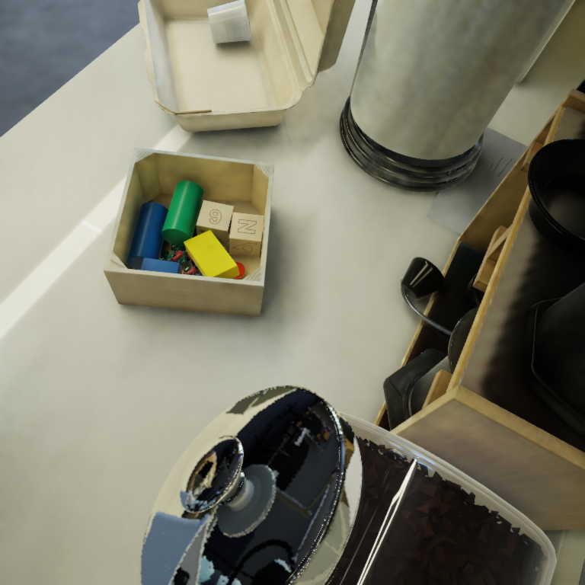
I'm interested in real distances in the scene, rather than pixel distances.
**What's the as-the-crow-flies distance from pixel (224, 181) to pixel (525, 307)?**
310 millimeters

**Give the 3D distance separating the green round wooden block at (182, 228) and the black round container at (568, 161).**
305 millimeters

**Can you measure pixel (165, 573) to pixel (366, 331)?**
284 millimeters

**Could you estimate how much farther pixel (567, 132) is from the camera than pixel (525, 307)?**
67 millimeters

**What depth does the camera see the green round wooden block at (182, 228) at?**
449 millimeters

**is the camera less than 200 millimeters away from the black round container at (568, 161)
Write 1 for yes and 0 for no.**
0

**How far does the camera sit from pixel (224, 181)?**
484 millimeters

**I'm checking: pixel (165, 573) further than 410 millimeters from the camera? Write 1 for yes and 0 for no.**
0

